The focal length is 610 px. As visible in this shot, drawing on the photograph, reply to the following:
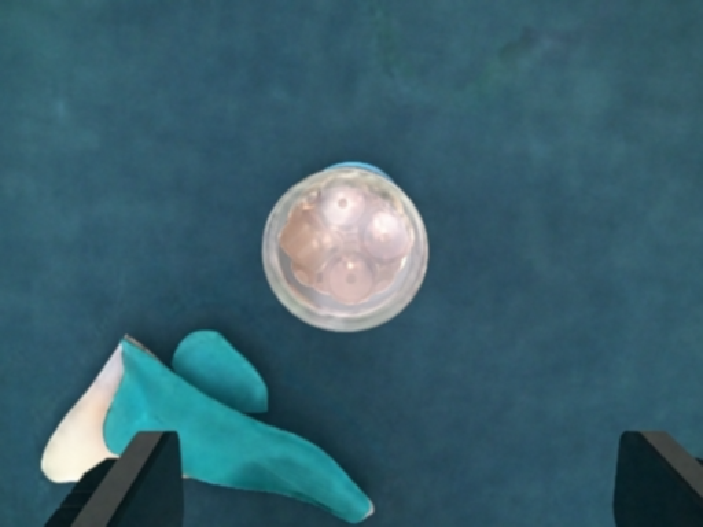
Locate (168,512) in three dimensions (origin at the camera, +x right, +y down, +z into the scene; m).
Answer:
(-0.033, 0.045, 0.111)

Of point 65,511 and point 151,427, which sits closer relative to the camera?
point 65,511

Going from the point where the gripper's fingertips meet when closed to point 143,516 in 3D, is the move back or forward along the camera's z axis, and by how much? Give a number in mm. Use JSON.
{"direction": "back", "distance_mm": 28}

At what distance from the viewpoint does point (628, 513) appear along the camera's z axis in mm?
115

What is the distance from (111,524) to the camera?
8.7 cm

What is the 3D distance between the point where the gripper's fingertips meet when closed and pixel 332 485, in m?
0.206

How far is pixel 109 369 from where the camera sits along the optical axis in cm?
31.8

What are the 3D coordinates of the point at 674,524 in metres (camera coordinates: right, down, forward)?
(0.052, 0.042, 0.099)

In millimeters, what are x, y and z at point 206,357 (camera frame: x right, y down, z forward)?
(-73, 47, 310)

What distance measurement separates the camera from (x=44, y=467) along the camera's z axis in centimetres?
33.2

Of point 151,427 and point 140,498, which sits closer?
point 140,498

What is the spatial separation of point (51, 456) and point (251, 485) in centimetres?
10.9

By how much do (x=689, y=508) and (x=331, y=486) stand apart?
244 mm

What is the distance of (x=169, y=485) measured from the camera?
11.2cm

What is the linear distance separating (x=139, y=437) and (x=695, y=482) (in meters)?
0.095

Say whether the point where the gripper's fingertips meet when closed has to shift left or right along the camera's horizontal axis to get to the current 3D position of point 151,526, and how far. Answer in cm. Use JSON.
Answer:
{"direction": "left", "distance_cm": 4.3}

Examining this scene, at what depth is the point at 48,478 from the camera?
33.4 cm

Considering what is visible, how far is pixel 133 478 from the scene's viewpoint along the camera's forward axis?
0.325 ft

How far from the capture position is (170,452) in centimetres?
11.3

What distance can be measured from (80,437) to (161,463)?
9.99 inches

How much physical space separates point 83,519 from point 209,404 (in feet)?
0.715

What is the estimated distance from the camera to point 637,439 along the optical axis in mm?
111

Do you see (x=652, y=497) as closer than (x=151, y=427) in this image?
Yes

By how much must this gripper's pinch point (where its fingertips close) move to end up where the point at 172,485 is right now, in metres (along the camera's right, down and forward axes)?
(-0.043, 0.001, -0.012)
